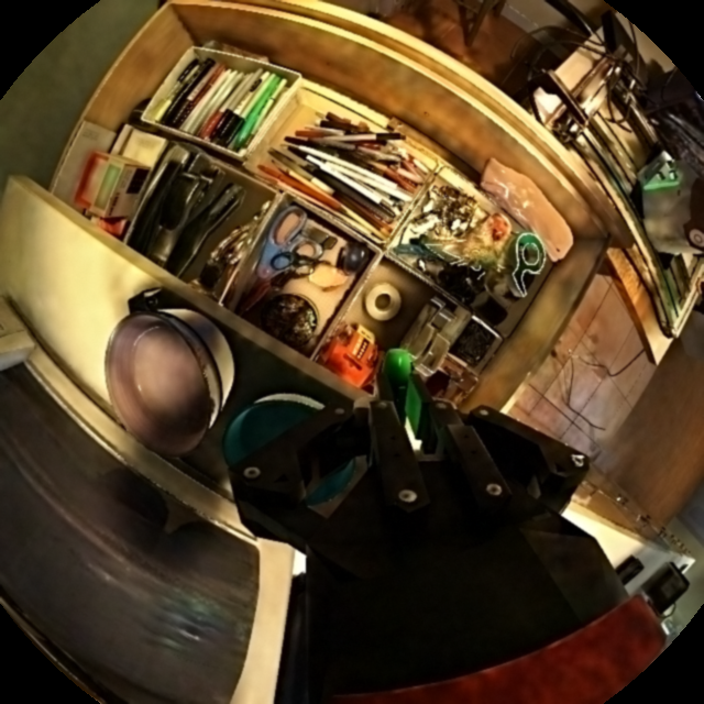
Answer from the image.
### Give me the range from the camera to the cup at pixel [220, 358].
about 210 mm

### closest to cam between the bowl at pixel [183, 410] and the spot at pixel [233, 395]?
the bowl at pixel [183, 410]

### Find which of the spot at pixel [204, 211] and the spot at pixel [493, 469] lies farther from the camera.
the spot at pixel [204, 211]

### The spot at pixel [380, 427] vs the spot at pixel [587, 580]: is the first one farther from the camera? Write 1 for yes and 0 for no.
1

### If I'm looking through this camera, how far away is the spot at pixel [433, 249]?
about 364 mm

